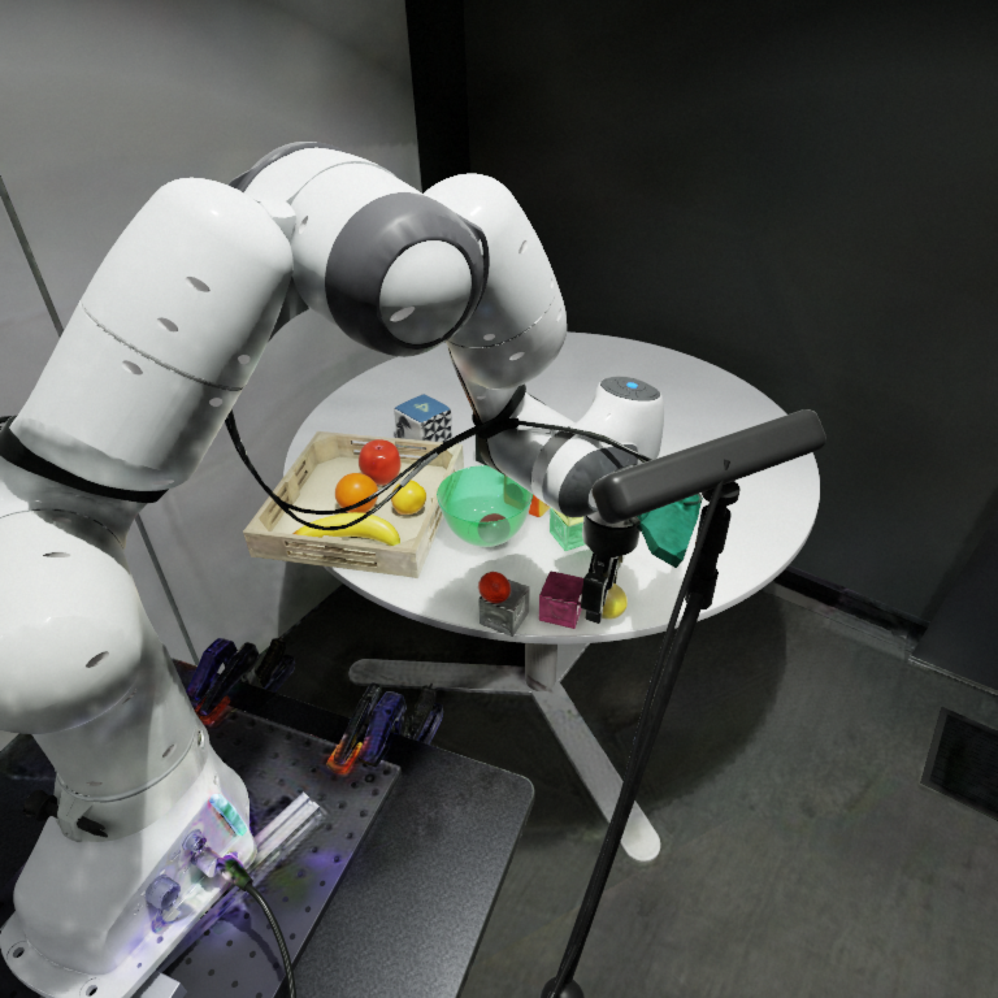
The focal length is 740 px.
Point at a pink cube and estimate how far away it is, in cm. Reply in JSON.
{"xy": [556, 591], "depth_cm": 103.7}
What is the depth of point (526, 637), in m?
1.04
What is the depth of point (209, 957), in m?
0.66
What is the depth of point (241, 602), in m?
1.84
